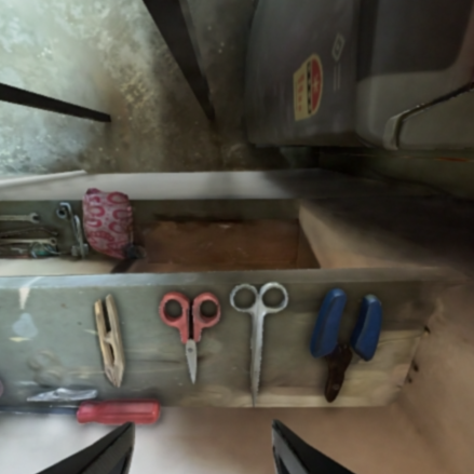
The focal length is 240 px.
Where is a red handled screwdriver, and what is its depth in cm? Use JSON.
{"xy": [145, 409], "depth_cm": 29.1}
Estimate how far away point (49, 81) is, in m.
1.397
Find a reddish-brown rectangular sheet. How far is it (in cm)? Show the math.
Pixel: (179, 237)
Opposite edges: (144, 242), (299, 240)
Size in pixels = √((299 − 144)² + (242 − 240)²) = 155 px
True size ≈ 43.9 cm
Distance = focal length × true size / size in pixels = 240 × 43.9 / 155 = 68.0 cm
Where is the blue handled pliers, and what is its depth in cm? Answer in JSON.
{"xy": [333, 353], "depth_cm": 26.9}
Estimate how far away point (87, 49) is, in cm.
134.2
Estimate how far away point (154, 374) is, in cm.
29.8
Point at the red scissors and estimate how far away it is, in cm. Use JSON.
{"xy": [191, 351], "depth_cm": 27.7}
